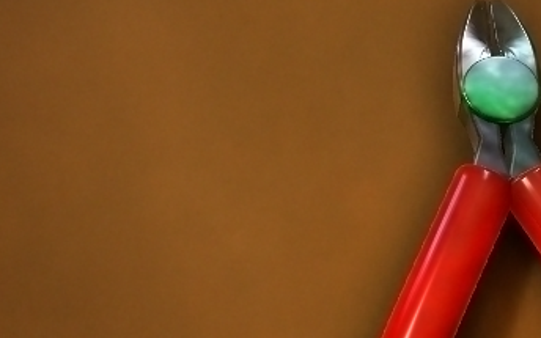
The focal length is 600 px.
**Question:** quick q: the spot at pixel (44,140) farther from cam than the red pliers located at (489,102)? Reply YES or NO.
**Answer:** YES

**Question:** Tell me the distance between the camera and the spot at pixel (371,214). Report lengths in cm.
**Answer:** 11.2 centimetres, roughly.

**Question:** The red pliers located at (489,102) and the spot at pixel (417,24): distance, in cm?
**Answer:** I'd say 3.3 centimetres.

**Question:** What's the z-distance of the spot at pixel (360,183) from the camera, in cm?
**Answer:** 11.4 centimetres or so.

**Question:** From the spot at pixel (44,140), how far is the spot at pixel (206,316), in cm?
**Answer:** Straight line: 5.1 centimetres.

